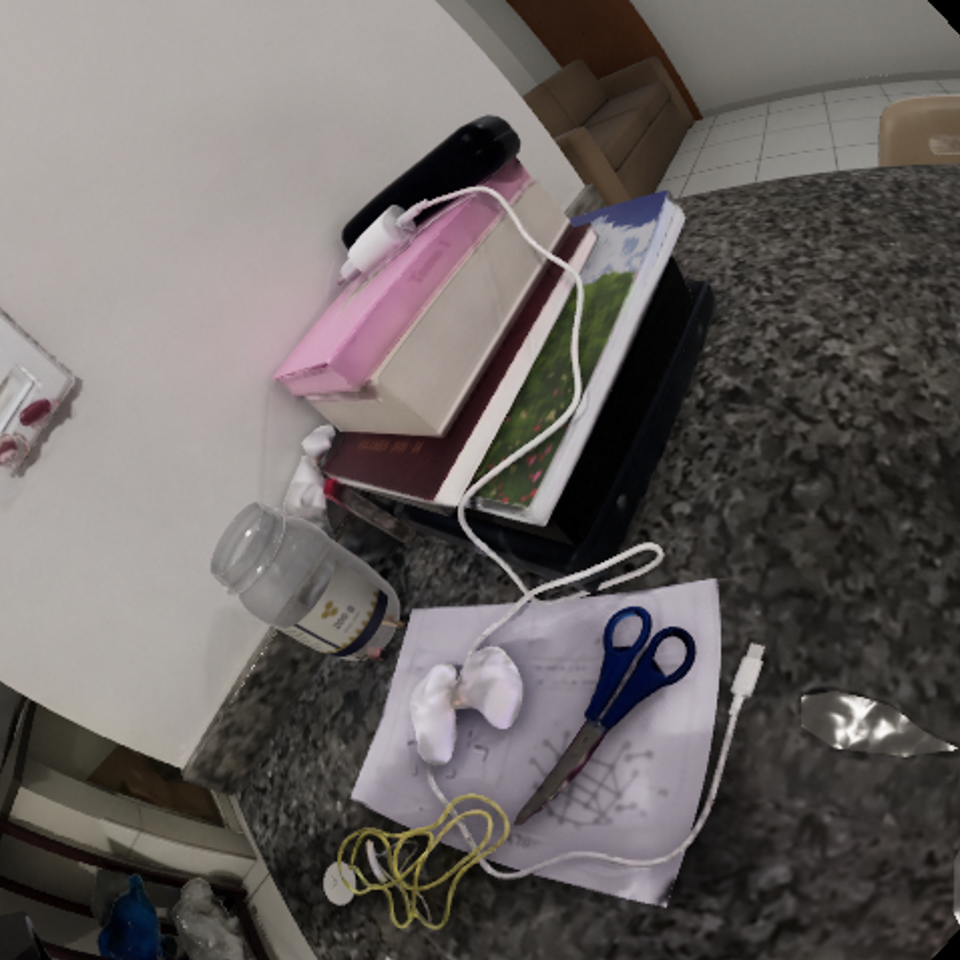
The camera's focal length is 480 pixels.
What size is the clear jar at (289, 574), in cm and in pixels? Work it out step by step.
Physical span ≈ 14.5 cm
Edges: (227, 528), (385, 645)
Apparent span = √((385 − 227)² + (645 − 528)²) = 197 px
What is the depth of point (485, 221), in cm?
27.6
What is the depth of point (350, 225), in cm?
33.6
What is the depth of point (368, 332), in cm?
24.6
